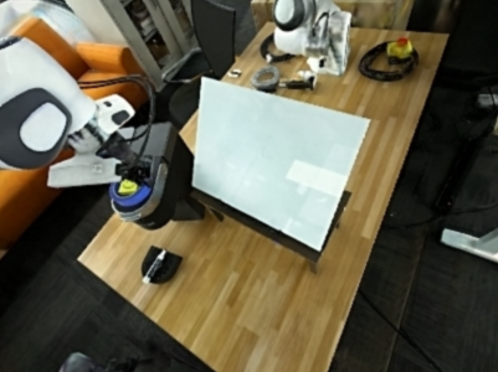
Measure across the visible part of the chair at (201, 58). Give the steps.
Actual size: about 69.3 cm
Edge pixels: (180, 123), (220, 5)
Size in pixels = sqrt((220 - 180)^2 + (123 - 5)^2) = 125 px
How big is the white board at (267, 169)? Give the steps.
Actual size: about 30.6 cm
Edge pixels: (254, 221), (286, 98)
Size in pixels = sqrt((286 - 254)^2 + (221 - 98)^2) = 127 px
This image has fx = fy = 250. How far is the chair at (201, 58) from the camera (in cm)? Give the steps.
Distance from the camera = focal length * actual size / size in pixels = 250 * 69.3 / 125 = 138.6 cm
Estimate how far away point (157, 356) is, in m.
1.400
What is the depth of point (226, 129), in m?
0.614
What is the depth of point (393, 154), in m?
0.875
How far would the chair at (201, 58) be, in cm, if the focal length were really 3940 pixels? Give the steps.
Distance from the camera = focal length * actual size / size in pixels = 3940 * 69.3 / 125 = 2184.3 cm
